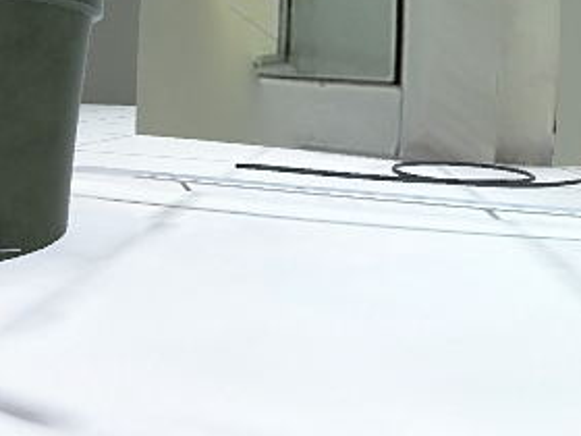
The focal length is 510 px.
Query: Let me know the depth of the long pale strip near 241,189.
Result: 0.489 m
Query: What distance separates the point at 15,63 from the camera?
Result: 0.244 m
Query: What's the z-distance of the point at 23,196 from the camera?
Result: 0.269 m
